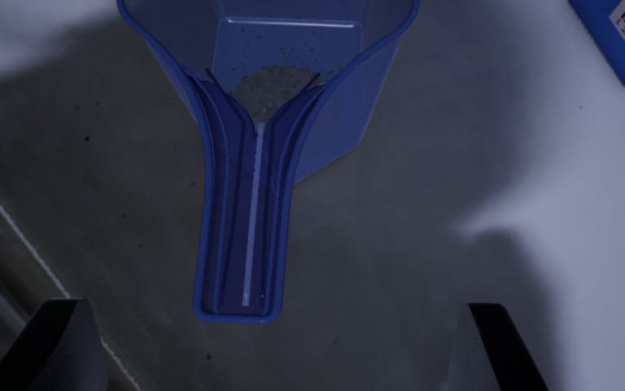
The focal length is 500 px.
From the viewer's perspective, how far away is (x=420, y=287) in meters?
0.153

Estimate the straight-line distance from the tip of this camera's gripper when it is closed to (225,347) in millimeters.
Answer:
63

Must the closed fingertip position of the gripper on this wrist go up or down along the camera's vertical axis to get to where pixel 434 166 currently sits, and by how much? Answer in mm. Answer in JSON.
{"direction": "up", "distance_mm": 32}

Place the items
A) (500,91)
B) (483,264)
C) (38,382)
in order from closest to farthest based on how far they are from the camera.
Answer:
(38,382), (483,264), (500,91)

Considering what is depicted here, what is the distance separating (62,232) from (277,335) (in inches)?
3.09

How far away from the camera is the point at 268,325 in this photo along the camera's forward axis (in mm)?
149

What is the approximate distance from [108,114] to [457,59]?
0.125 meters

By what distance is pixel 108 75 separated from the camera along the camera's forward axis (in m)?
0.177

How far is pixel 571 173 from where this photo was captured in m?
0.166

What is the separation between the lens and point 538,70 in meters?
0.180

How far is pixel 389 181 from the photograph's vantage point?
16.4 cm

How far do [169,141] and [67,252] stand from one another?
0.159 feet

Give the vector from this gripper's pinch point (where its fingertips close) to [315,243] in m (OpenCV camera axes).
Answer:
(0.007, -0.007, 0.064)

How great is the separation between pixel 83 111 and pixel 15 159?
28 millimetres

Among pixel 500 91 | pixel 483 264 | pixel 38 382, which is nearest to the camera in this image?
pixel 38 382

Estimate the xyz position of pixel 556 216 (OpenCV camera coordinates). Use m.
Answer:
(0.078, 0.007, 0.161)

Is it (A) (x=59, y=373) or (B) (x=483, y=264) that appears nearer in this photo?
(A) (x=59, y=373)

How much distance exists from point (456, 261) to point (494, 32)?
3.51 inches

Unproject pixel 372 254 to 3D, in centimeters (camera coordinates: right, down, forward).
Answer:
(1.9, 1.8, 15.6)

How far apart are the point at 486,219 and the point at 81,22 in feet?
0.525

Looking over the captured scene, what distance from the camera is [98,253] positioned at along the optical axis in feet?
0.522

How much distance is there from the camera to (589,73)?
17.9cm

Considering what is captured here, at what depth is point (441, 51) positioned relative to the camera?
0.597 ft

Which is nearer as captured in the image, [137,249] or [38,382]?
[38,382]

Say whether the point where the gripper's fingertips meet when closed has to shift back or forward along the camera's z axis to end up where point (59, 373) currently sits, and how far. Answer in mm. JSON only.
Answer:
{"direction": "back", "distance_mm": 20}

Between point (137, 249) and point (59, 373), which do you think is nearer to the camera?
point (59, 373)

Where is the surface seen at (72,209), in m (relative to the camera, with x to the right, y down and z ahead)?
(-0.079, 0.005, 0.163)
